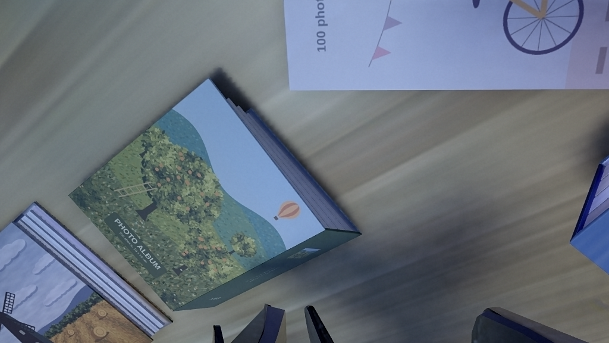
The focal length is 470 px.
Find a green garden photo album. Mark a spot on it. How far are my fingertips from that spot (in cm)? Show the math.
Where the fingertips would meet: at (379, 303), depth ≈ 10.5 cm
Green garden photo album: at (200, 230), depth ≈ 36.1 cm
Ahead = object depth - fingertip depth = 36.1 - 10.5 = 25.6 cm
Right of the fingertips ≈ -9.7 cm
Down from the fingertips ≈ 1.6 cm
Distance = sqrt(ahead^2 + right^2 + down^2) = sqrt(25.6^2 + (-9.7)^2 + 1.6^2) = 27.4 cm
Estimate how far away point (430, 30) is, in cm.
24.3
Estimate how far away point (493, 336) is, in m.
0.097
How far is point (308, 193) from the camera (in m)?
0.341
